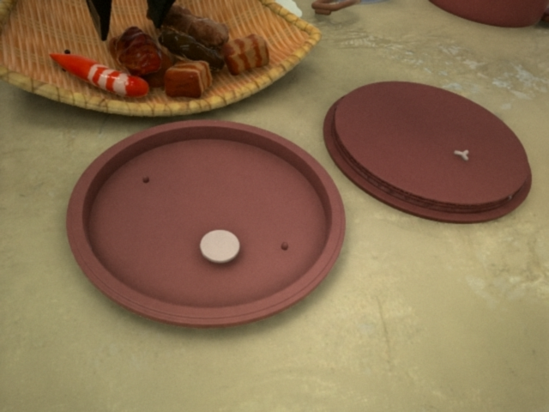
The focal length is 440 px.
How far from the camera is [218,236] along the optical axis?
0.22 m

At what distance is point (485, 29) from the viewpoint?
1.526 ft

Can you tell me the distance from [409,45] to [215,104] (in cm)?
22.4

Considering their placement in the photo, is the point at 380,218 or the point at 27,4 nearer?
the point at 380,218

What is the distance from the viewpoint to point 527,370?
0.20 meters

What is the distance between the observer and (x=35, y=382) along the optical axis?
17.3 centimetres

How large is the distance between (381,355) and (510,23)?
43.1 centimetres

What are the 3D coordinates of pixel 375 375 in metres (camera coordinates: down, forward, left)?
(0.073, 0.191, -0.044)

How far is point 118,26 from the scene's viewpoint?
34.9 centimetres

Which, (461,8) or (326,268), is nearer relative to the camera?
(326,268)

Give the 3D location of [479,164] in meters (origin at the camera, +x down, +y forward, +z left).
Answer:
(-0.027, 0.283, -0.132)

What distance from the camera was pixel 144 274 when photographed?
8.23 inches

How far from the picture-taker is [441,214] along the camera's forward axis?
10.18 inches

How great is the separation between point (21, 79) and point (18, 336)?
0.492ft

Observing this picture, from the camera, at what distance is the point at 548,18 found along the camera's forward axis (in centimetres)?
48.1

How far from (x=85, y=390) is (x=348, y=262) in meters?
0.14

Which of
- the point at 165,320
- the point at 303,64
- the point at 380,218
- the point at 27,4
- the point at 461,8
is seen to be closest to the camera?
the point at 165,320
